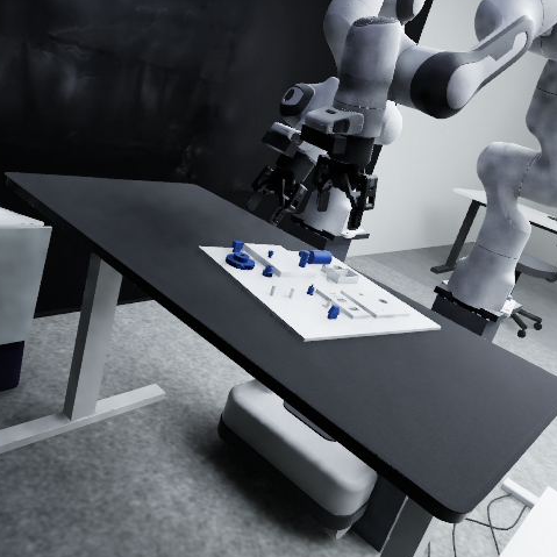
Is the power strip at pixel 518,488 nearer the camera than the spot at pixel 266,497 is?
no
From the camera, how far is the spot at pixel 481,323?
The depth is 131cm.
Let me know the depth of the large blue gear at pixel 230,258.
Somewhere near 112cm.
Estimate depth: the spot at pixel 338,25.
It's about 121cm away.
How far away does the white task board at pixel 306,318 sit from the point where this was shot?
About 97cm from the camera.
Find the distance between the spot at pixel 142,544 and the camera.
That's 136cm.
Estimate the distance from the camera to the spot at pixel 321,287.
Around 114cm.
